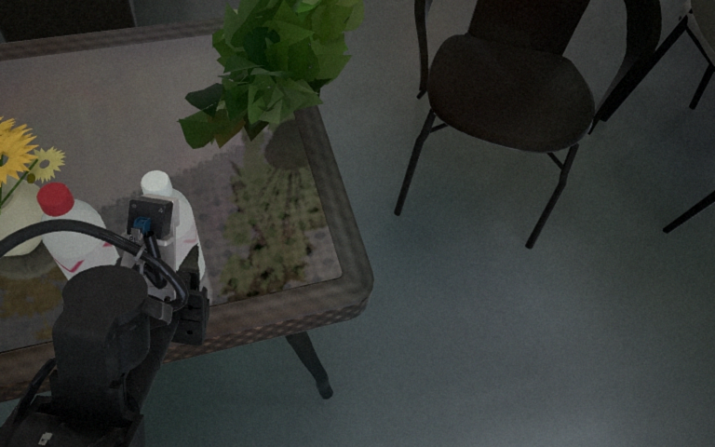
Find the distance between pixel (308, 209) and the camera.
approx. 3.3 feet
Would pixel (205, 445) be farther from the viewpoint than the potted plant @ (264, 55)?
yes
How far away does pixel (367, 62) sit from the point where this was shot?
approx. 6.9 feet
